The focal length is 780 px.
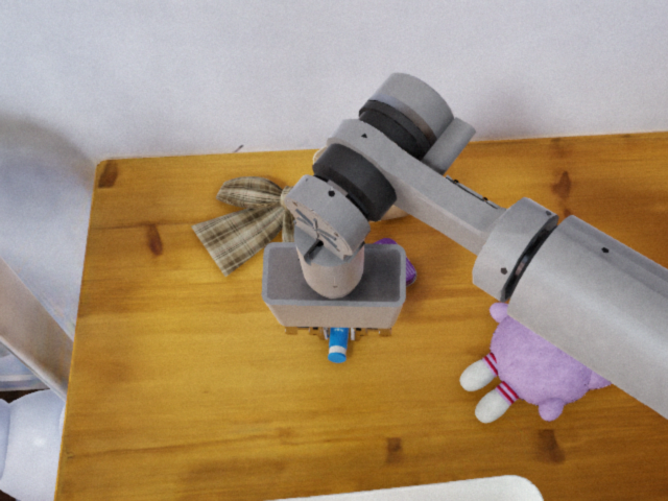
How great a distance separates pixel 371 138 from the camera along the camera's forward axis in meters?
0.391

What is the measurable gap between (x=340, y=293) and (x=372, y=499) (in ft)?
0.603

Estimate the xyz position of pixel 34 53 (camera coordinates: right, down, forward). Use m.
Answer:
(-0.278, -0.183, 0.722)

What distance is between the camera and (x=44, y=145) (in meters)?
0.834

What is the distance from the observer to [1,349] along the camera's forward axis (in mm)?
1261

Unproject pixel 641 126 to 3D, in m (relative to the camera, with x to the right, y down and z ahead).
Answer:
(0.341, -0.137, 0.863)

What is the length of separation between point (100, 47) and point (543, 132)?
0.473 meters

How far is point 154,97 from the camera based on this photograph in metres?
0.781

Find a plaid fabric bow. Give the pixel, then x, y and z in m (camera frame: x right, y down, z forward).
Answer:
(260,222), at (-0.075, -0.028, 0.795)

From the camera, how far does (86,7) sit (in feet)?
2.230

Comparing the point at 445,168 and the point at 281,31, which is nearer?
the point at 445,168

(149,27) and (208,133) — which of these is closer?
(149,27)

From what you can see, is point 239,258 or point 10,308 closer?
point 10,308

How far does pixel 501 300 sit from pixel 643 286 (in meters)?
0.068

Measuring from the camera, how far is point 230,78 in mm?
764

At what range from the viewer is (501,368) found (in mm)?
686

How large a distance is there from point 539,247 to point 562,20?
43.9 centimetres

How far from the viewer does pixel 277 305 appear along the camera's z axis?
20.75 inches
